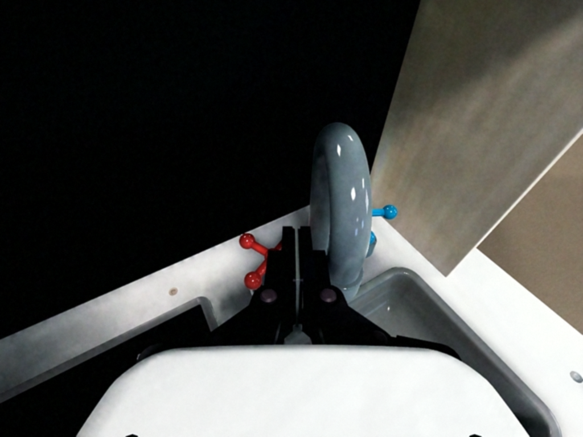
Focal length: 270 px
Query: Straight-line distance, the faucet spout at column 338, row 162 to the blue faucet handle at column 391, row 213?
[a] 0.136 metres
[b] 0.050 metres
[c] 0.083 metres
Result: [a] 0.136 metres
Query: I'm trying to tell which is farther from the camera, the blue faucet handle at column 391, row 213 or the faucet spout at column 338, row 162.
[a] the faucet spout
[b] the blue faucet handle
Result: [b] the blue faucet handle
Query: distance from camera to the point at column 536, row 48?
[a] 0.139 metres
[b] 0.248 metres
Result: [a] 0.139 metres
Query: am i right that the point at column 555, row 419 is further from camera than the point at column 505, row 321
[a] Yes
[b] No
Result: [b] No
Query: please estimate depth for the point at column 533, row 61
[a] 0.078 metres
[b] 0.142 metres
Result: [b] 0.142 metres
